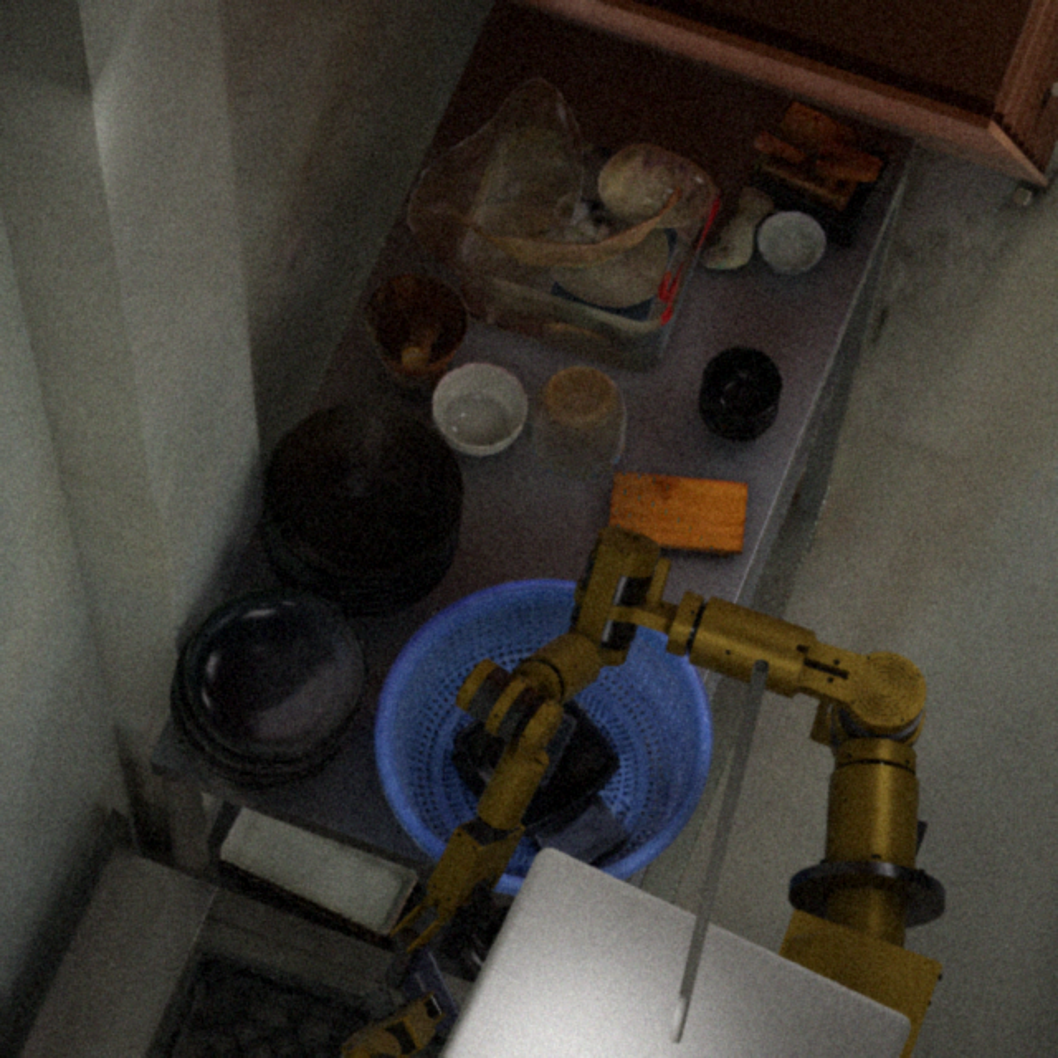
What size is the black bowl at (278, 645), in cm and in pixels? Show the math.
Real span: about 21.3 cm
Opposite edges: (183, 669), (366, 669)
Apparent span = 366 - 183 = 183 px
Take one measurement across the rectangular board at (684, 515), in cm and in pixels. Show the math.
Real span: about 16.9 cm
Opposite edges: (610, 508), (745, 521)
Apparent span = sqrt((745 - 610)^2 + (521 - 508)^2) = 136 px
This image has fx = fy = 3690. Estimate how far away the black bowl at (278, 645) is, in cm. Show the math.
Depth = focal length * real span / apparent span = 3690 * 21.3 / 183 = 429.5 cm
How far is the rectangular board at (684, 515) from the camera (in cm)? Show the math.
Depth = focal length * real span / apparent span = 3690 * 16.9 / 136 = 458.5 cm
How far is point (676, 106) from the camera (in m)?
4.869
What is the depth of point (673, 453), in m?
4.653
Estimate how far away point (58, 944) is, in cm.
459.7
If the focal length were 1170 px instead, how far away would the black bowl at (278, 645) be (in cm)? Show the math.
Depth = focal length * real span / apparent span = 1170 * 21.3 / 183 = 136.2 cm
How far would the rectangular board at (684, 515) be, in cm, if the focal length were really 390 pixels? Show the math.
Depth = focal length * real span / apparent span = 390 * 16.9 / 136 = 48.5 cm
